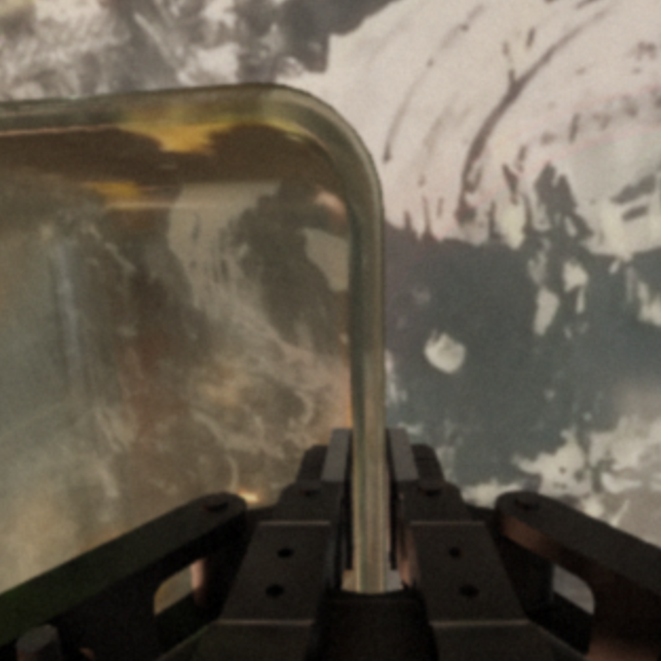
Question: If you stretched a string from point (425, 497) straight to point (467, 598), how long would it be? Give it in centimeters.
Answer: ~3.8cm

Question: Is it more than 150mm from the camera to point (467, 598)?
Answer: no

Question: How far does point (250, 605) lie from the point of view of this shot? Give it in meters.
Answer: That's 0.069m.

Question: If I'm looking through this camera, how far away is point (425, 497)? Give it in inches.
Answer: Somewhere near 4.2in.

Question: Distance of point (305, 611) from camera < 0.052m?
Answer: no

